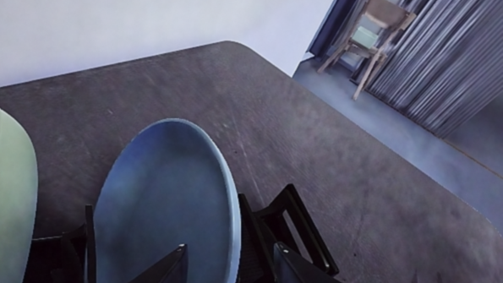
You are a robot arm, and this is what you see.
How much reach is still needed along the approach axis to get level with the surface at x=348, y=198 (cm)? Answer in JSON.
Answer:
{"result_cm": 34.4}
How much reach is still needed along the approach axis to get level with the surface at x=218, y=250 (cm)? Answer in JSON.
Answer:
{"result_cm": 5.7}
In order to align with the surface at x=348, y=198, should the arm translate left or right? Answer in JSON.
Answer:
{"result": "right"}
